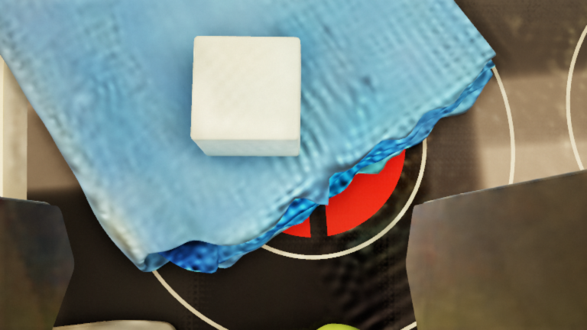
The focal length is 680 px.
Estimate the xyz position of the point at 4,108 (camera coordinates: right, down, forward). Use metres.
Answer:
(-0.079, -0.015, 0.186)

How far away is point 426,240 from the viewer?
0.084 m

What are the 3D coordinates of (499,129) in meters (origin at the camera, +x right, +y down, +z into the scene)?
(0.055, -0.009, 0.181)

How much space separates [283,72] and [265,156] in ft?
0.093

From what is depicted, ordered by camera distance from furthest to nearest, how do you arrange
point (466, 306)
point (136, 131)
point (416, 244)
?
1. point (136, 131)
2. point (416, 244)
3. point (466, 306)

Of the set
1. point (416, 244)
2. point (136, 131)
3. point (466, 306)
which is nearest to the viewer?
point (466, 306)

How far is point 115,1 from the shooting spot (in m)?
0.181

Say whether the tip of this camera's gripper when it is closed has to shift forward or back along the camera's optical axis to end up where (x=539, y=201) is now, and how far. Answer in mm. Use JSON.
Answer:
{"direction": "back", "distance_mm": 48}

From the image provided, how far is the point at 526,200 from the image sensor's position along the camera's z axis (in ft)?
0.169

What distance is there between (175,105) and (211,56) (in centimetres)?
2.7

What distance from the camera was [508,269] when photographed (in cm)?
5.6

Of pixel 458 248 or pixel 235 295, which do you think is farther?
pixel 235 295

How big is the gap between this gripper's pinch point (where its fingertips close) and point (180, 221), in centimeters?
7.5

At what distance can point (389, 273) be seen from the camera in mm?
176

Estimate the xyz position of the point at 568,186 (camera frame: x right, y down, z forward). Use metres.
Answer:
(0.018, 0.001, 0.044)

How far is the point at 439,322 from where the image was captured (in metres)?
0.079

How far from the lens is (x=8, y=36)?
0.179 metres

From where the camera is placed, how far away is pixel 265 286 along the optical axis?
0.577 feet

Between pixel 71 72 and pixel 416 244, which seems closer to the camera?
pixel 416 244

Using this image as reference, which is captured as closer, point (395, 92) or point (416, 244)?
point (416, 244)

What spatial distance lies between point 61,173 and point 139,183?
2.6cm

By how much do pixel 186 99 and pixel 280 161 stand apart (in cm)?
2.9

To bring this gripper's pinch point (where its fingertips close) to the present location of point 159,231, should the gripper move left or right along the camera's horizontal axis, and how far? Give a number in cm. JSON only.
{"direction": "left", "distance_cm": 2.5}

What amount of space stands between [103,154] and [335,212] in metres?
0.062

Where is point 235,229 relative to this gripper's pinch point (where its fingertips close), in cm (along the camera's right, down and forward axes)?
(-0.7, 0.6, 7.3)

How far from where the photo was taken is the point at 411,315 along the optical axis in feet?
0.570
